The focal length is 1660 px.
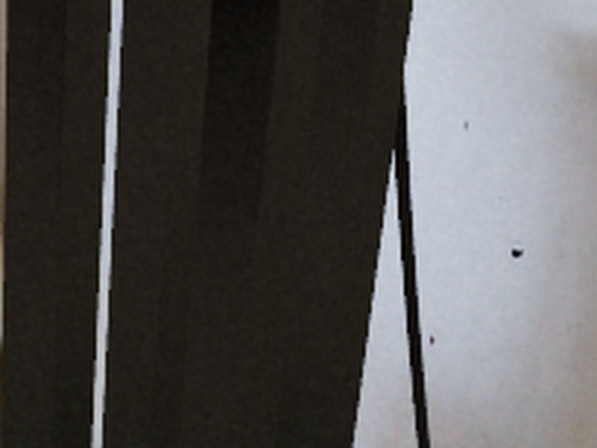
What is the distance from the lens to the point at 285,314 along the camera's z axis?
670 mm

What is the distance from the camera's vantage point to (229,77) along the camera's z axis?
0.61 m

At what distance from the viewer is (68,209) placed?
685mm

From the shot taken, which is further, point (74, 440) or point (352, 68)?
point (74, 440)

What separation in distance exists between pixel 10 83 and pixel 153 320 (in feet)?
0.53

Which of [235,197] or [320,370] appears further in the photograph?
[320,370]

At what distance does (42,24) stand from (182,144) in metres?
0.12

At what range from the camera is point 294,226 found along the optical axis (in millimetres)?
650

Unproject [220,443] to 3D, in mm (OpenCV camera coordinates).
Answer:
(-32, 90, 679)

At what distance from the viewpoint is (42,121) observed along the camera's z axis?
2.187 ft

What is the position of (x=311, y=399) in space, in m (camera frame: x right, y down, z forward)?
(0.006, 0.079, 0.747)

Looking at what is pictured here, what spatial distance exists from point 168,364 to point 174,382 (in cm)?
1.5

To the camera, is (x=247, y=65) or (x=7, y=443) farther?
(x=7, y=443)

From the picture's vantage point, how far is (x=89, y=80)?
667 millimetres

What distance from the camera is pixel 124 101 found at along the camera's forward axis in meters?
0.74

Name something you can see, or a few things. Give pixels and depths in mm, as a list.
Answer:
- bench grinder (270, 1): 585 mm

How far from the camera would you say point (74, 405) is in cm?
74.1

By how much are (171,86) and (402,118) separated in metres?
0.10
